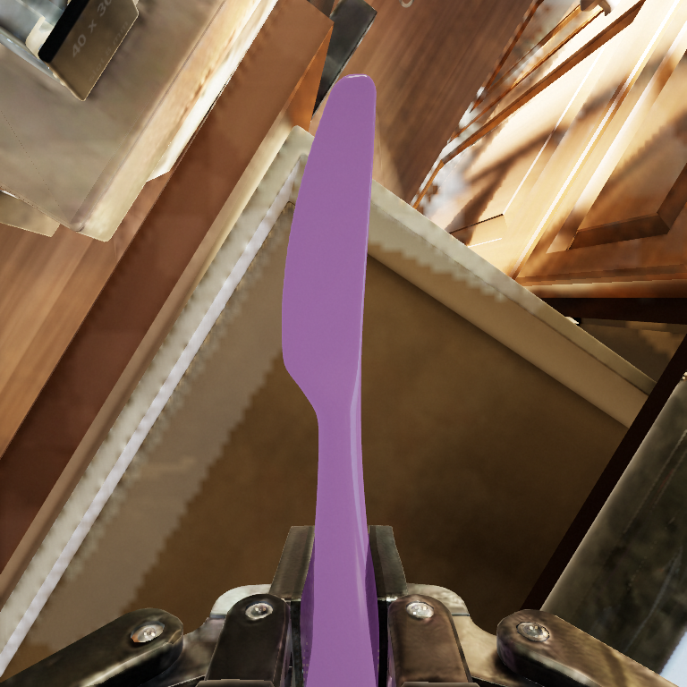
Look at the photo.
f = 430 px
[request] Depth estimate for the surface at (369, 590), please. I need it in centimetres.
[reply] 10.5
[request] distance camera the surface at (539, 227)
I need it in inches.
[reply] 12.8
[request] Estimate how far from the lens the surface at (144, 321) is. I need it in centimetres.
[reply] 14.3
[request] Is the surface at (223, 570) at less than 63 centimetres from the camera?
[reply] yes
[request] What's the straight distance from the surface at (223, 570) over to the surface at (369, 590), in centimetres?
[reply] 20.6
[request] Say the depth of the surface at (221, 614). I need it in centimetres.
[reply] 8.7
